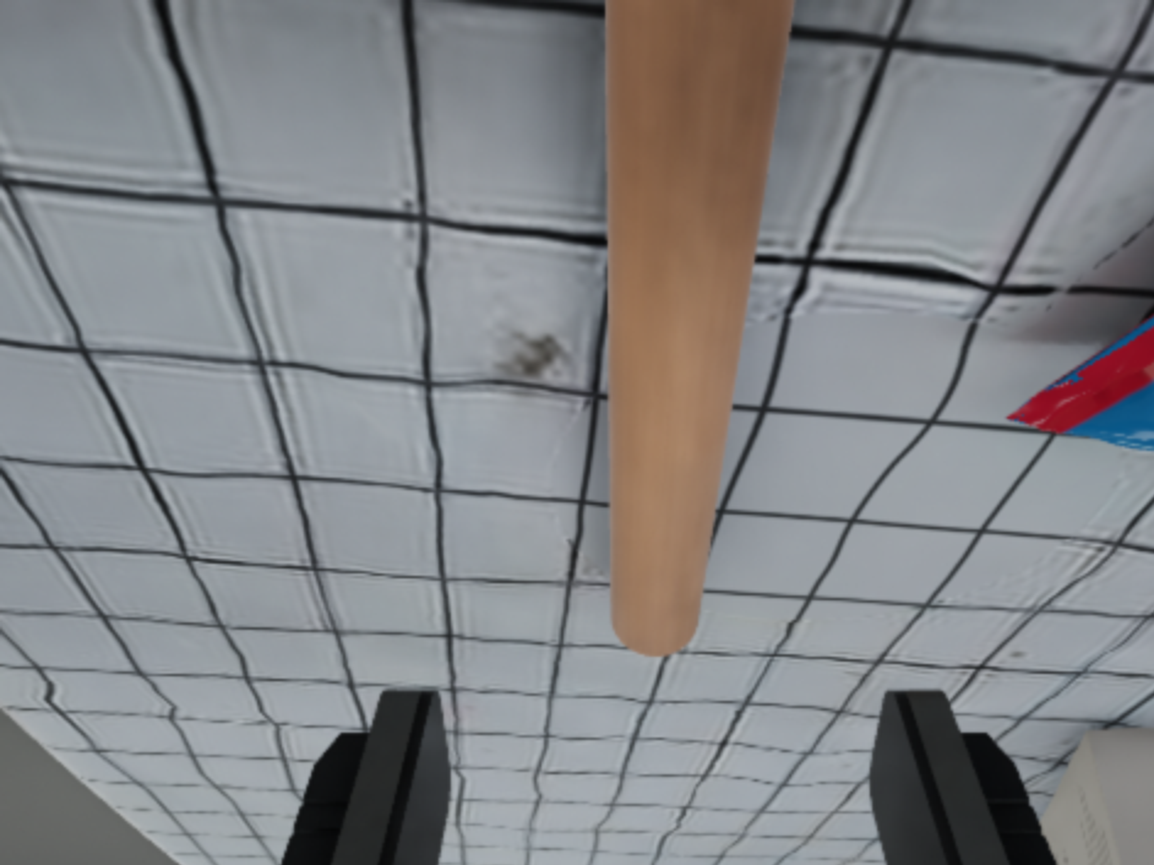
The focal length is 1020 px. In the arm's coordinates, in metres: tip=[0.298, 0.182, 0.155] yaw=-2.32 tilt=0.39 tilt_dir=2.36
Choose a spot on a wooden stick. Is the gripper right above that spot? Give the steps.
Wooden stick: pixel (719, 91)
Where the gripper would land: (658, 320)
Offset right in the picture ~ 0.007 m
Offset up in the picture ~ 0.046 m
Picture right, in the arm's axes = (cos(yaw), sin(yaw)) = (cos(-2.32), sin(-2.32)) = (-0.681, -0.732)
Picture up, in the arm's axes = (-sin(yaw), cos(yaw)) = (0.732, -0.681)
Move = offset right * picture right + offset up * picture up = 0.007 * (-0.681, -0.732) + 0.046 * (0.732, -0.681) = (0.029, -0.036) m
New position = tip + move = (0.298, 0.182) + (0.029, -0.036) = (0.327, 0.146) m
Length of the move = sqrt(0.029**2 + (-0.036)**2) = 0.046 m
Lined up (within 0.02 m)? 0.046 >= 0.02, so no
